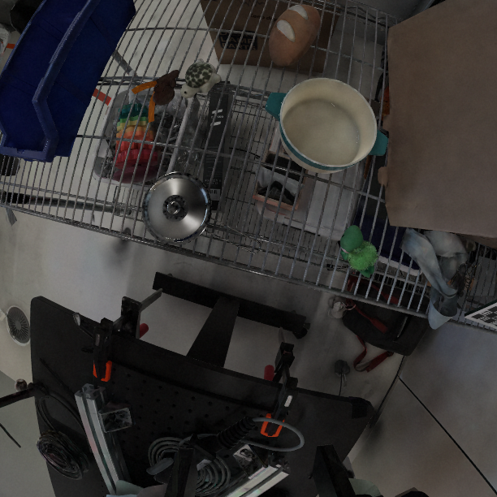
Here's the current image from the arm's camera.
Is the silver pot lid at pixel (175, 200) small enough across to fit a 7 in opening? Answer: Yes
Straight-line distance, the rucksack at pixel (404, 330) to the brown ovoid at pixel (291, 32)? Round it. Answer: They're about 41 in apart.
Tell me: the light blue cloth at pixel (455, 244) or the brown ovoid at pixel (291, 32), which is nearer the camera? Answer: Looks like the brown ovoid.
